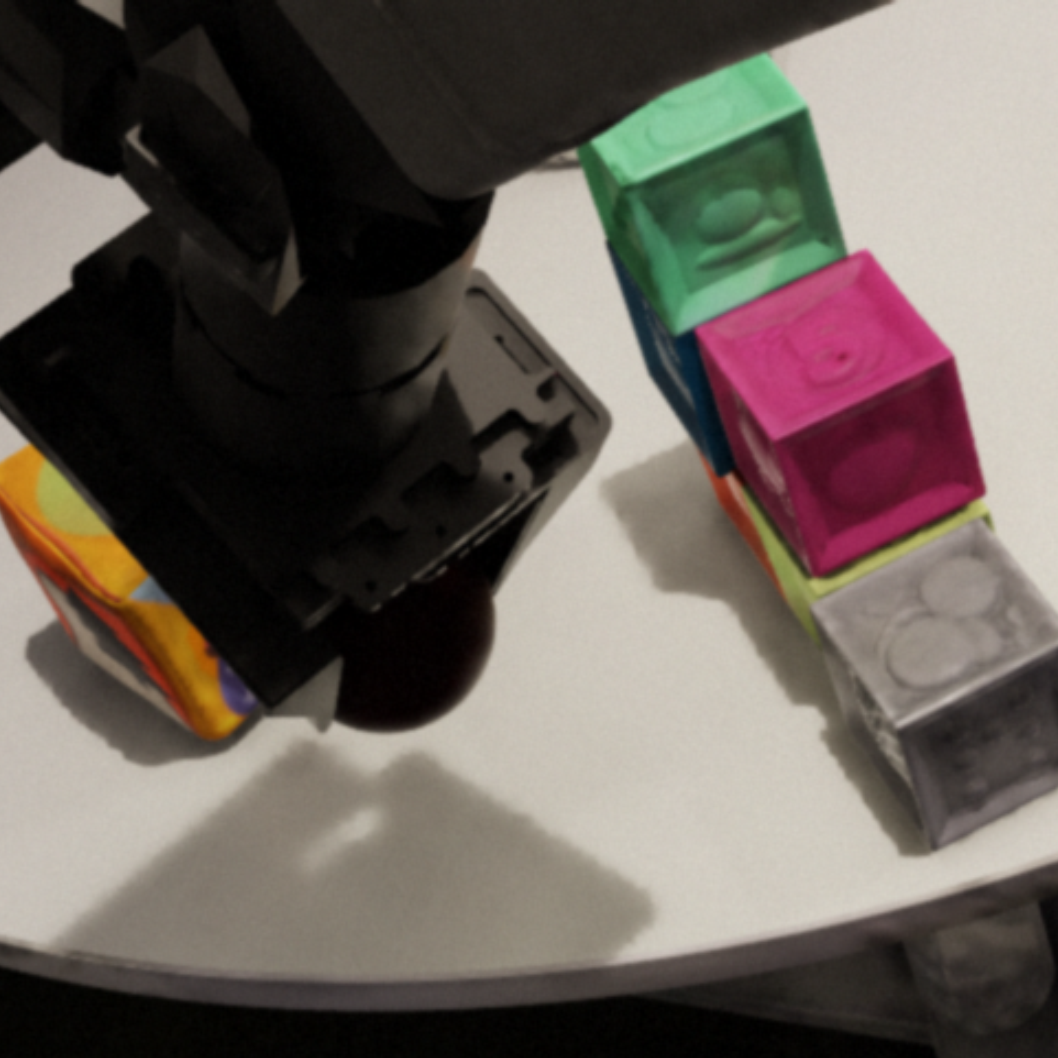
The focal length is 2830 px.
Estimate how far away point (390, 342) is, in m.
0.54
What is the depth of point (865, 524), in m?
0.77
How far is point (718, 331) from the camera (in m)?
0.77
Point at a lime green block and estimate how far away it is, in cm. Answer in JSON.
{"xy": [786, 559], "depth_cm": 82.5}
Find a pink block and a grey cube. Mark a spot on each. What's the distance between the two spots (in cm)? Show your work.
Pink block: at (834, 394), depth ≈ 75.0 cm
Grey cube: at (940, 630), depth ≈ 75.2 cm
Gap across the image ≈ 6.8 cm
Depth gap = 75.2 - 75.0 = 0.2 cm
Distance = √(gap across the image² + depth gap²) = √(6.8² + 0.2²) = 6.8 cm
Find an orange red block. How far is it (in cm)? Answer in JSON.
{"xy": [742, 513], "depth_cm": 86.8}
